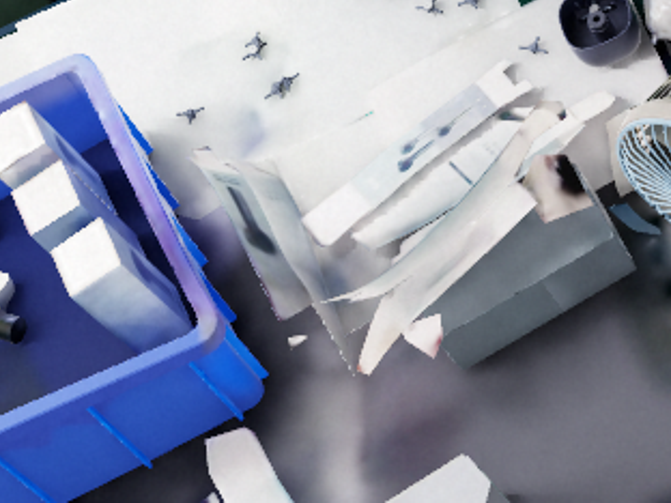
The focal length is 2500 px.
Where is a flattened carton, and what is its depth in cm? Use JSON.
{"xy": [454, 256], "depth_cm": 271.9}
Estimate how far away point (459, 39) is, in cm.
304.3
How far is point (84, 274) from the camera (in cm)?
275.1
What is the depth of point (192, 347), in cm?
273.0
